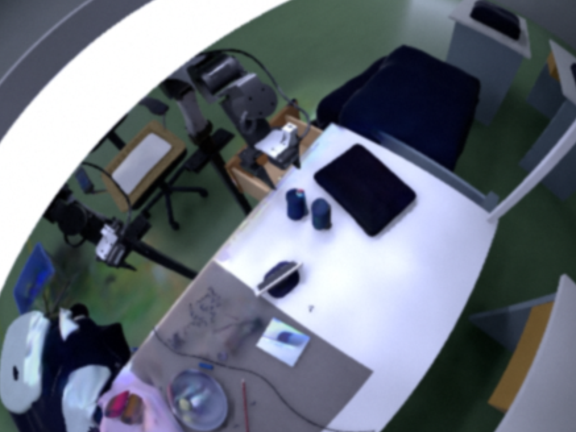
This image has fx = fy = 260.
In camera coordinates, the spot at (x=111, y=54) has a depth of 8.5 inches.
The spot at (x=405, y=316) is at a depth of 20.8 inches.
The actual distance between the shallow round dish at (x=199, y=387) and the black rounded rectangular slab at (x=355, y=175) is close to 26.3 inches.
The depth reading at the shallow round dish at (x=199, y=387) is 20.1 inches.
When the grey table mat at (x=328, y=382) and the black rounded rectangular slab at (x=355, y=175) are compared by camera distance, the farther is the black rounded rectangular slab.
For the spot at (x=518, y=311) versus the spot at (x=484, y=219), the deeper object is the spot at (x=518, y=311).
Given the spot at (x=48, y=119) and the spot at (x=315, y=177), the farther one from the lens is the spot at (x=315, y=177).
